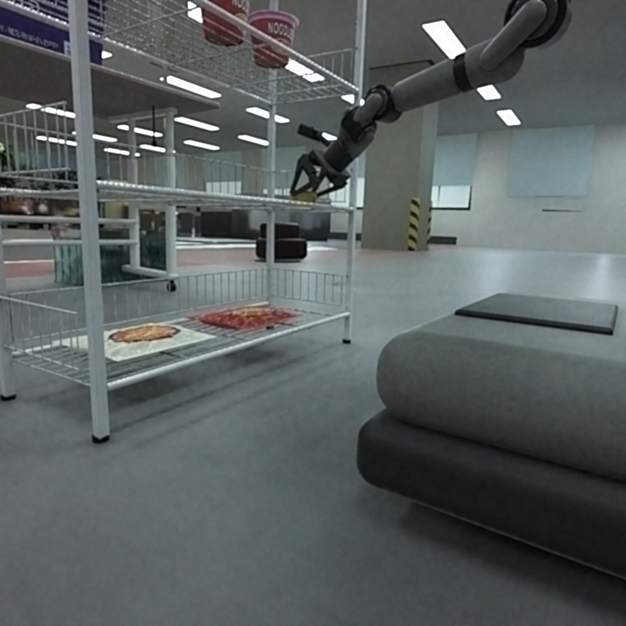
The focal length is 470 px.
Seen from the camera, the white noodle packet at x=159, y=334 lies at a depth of 78cm.
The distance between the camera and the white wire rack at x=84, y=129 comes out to 53cm.
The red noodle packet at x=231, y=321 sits 93cm from the camera.
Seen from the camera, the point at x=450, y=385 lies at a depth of 39cm.
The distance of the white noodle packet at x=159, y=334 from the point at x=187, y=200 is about 23cm.
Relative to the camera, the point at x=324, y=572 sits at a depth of 39cm.
